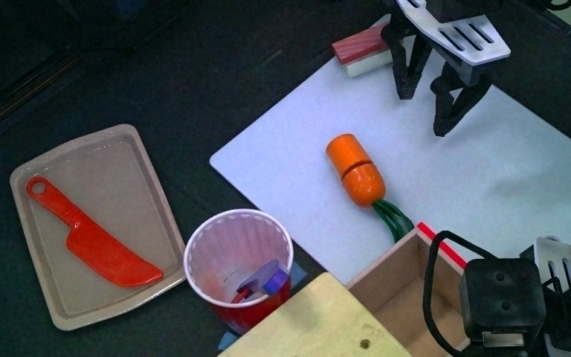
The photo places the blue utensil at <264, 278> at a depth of 883mm.
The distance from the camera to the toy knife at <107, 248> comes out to 1080mm.
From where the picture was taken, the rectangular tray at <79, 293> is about 1063mm away.
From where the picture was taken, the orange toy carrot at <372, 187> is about 1032mm away.
